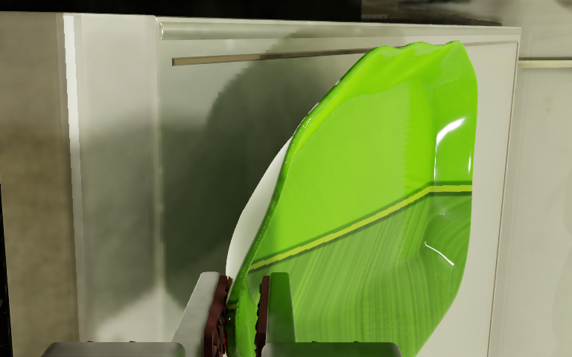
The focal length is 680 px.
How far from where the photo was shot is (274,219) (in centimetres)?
22.8

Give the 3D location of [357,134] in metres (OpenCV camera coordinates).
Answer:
(0.030, -0.018, 0.282)

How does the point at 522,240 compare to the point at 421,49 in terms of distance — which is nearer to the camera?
the point at 421,49

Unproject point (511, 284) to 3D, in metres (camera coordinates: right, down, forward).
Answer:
(0.250, 0.118, 0.755)

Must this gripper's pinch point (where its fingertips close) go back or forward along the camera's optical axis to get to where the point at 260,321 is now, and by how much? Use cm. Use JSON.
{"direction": "back", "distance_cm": 3.4}

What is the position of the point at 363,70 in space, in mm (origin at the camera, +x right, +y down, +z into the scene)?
(28, -39, 244)

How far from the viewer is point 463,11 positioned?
723 millimetres

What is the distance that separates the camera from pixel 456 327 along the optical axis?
23.73 inches

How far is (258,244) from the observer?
18.1 centimetres

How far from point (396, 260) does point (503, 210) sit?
0.44 metres

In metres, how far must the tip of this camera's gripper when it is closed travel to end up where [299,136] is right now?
0.05

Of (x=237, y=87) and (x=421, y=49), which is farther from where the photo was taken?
(x=421, y=49)

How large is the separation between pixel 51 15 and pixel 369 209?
6.63 inches

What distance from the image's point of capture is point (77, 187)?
0.617 ft

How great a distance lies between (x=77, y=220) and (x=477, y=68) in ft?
1.41

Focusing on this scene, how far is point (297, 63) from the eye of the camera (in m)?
0.29

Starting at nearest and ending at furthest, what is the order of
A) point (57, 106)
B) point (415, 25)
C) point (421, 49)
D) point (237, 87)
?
point (57, 106)
point (237, 87)
point (421, 49)
point (415, 25)

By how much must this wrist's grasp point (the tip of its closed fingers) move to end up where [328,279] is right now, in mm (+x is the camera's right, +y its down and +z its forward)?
(29, 5, 75)

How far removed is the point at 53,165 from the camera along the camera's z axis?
18.9cm

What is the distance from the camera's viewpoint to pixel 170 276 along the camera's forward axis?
0.753 ft

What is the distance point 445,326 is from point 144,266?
1.331ft

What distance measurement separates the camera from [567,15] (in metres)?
0.67

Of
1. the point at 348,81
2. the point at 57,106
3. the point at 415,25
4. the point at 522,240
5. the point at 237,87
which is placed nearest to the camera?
the point at 57,106

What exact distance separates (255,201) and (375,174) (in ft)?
0.36

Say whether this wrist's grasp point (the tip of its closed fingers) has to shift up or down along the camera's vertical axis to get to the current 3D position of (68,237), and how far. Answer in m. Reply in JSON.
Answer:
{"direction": "up", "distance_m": 0.019}

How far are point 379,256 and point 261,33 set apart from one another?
0.402 ft
